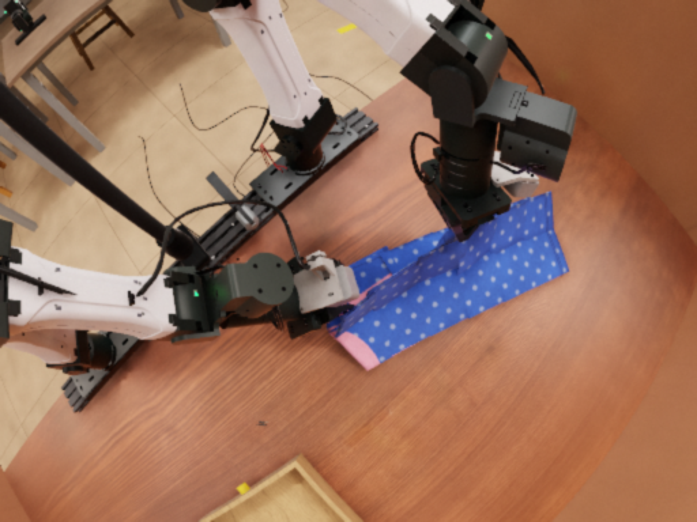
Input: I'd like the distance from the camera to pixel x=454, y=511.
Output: Approx. 44.5 cm.
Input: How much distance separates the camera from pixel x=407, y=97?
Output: Approx. 65.3 cm.
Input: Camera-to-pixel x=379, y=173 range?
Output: Approx. 60.6 cm.
